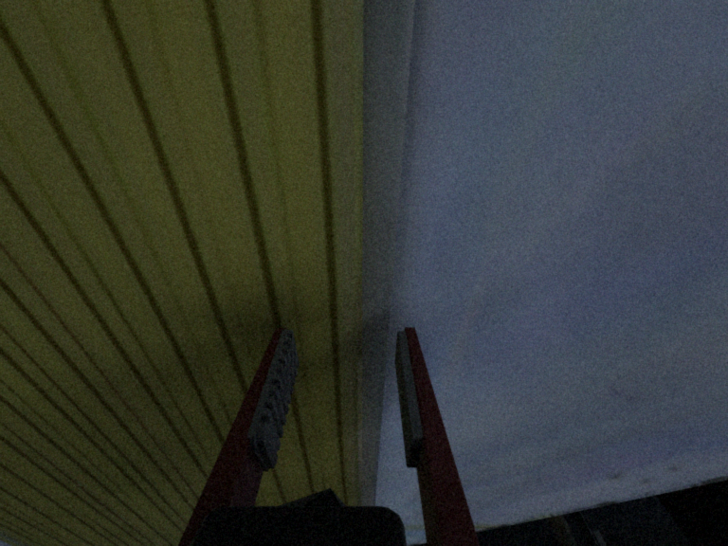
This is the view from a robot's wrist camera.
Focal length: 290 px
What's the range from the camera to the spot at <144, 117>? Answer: 84 millimetres
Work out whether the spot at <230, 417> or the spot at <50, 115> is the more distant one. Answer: the spot at <230, 417>
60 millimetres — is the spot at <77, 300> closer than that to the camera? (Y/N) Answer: N
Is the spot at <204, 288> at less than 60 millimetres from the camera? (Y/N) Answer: N
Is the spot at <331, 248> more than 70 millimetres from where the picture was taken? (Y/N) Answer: Y
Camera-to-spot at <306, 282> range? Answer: 116 millimetres
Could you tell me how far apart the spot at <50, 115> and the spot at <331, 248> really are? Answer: 90 millimetres
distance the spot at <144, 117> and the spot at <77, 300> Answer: 89 millimetres
